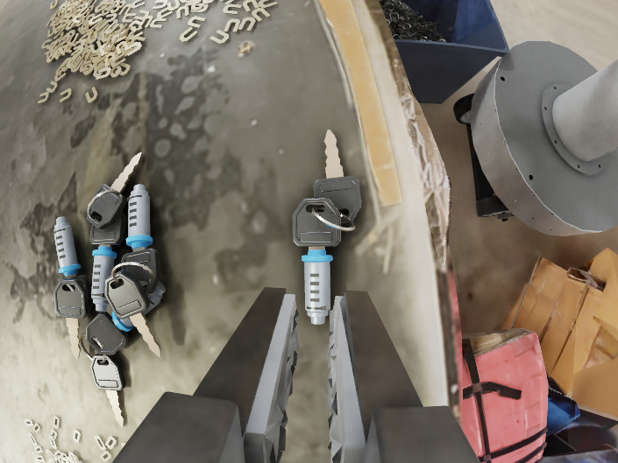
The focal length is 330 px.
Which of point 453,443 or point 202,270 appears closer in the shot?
point 453,443

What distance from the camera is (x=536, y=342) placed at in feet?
1.38

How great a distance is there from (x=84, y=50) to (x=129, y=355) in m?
0.23

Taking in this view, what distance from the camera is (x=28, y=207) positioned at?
183 mm

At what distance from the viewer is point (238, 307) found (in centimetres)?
17.1

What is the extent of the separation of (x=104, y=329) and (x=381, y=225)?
16.7 cm

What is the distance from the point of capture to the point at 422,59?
712 mm

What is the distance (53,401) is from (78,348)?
0.07 meters

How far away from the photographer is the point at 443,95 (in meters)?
0.93

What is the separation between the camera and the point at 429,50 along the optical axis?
0.66m

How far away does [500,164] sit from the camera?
67.8cm

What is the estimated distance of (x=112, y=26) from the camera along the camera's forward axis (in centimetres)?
19.2

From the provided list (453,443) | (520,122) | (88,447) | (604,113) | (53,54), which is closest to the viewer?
(453,443)

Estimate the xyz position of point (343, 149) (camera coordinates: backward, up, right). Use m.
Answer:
(-0.177, 0.045, 0.018)

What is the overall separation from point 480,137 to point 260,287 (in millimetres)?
763

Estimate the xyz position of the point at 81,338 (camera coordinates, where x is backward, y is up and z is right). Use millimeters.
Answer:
(-165, -63, -141)

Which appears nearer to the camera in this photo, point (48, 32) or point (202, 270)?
point (202, 270)
